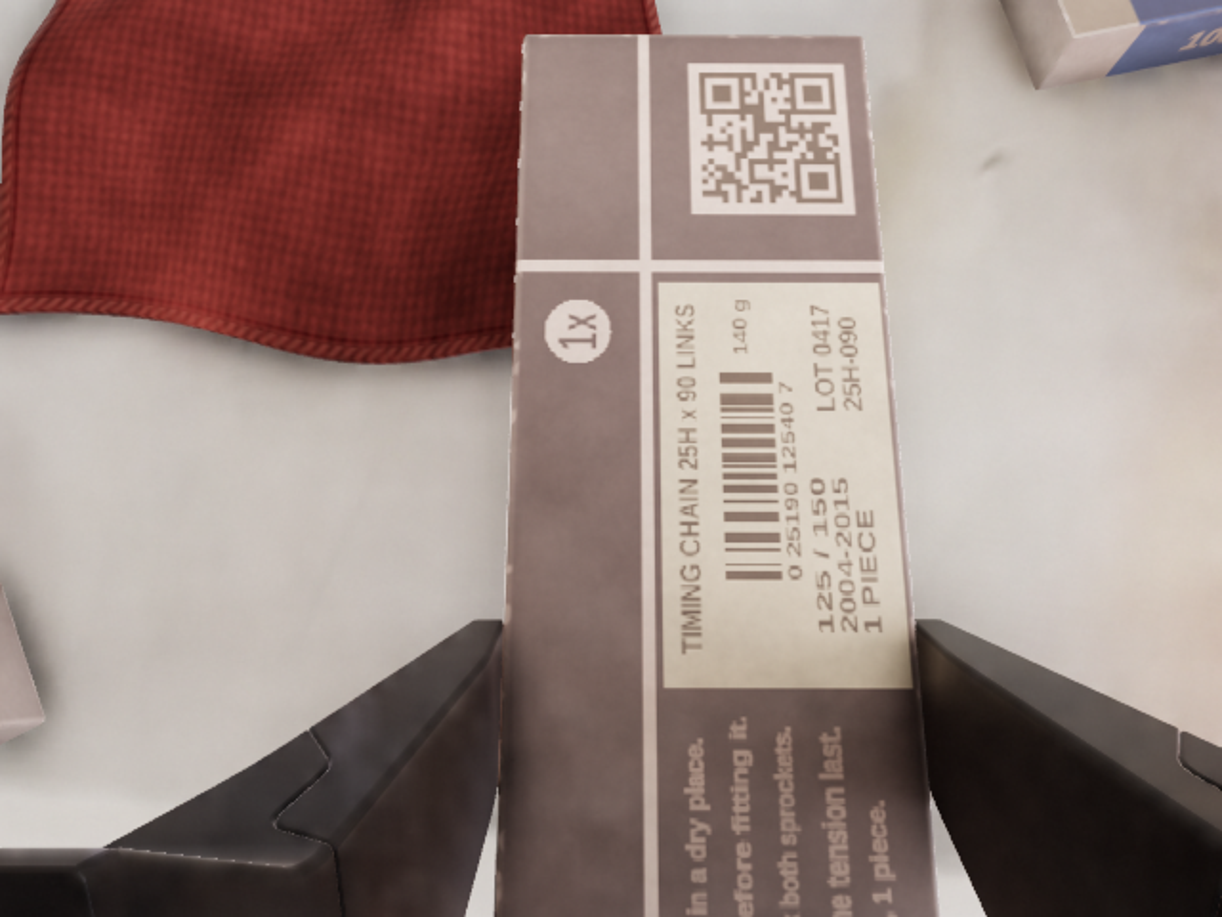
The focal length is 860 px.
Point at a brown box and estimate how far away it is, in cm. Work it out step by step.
Location: (766, 417)
Endpoints: (507, 475), (900, 475)
Apparent span = 900 - 507 = 393 px
Real span: about 4.9 cm
Distance from the camera = focal length * real span / apparent span = 860 * 4.9 / 393 = 10.7 cm
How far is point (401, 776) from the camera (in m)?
0.069
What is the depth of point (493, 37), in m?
0.170
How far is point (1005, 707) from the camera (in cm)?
8.2
